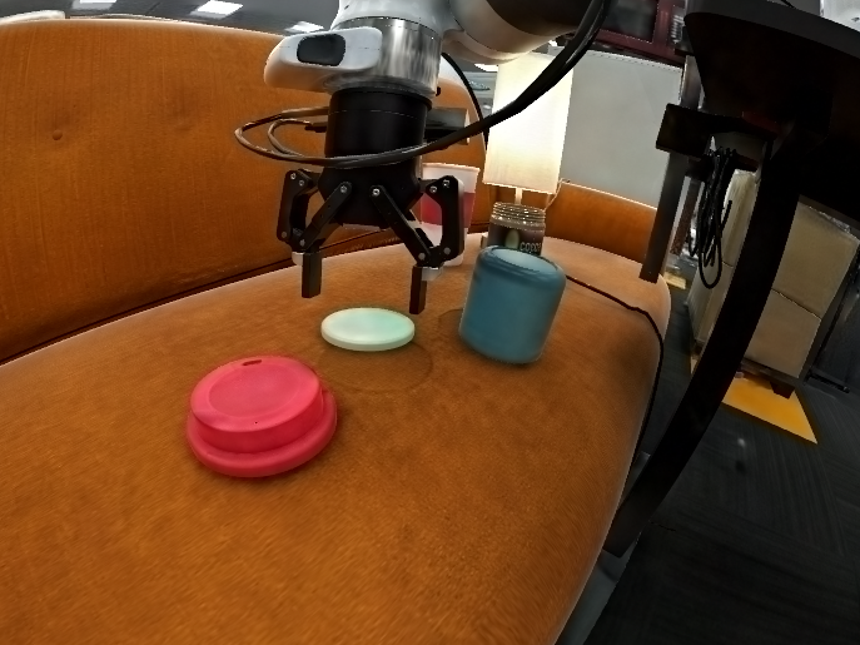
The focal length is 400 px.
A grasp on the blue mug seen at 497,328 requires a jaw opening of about 3.1 inches.
